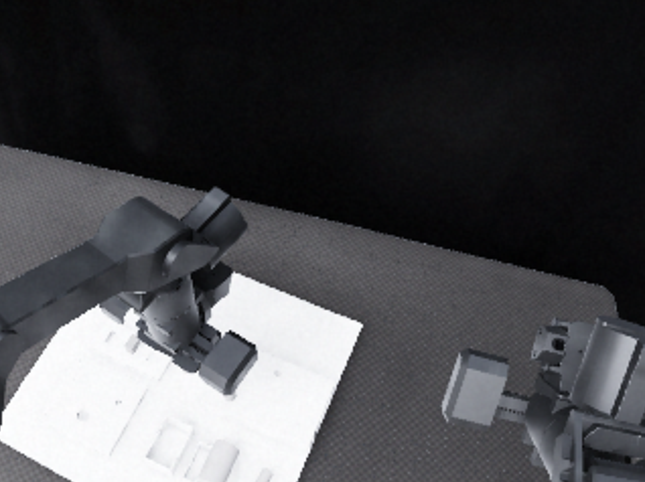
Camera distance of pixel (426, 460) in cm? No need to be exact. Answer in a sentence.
It's 83 cm away.

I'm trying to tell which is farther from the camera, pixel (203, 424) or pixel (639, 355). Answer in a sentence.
My answer is pixel (203, 424).

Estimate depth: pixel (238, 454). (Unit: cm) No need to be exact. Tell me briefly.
Looks like 78 cm.

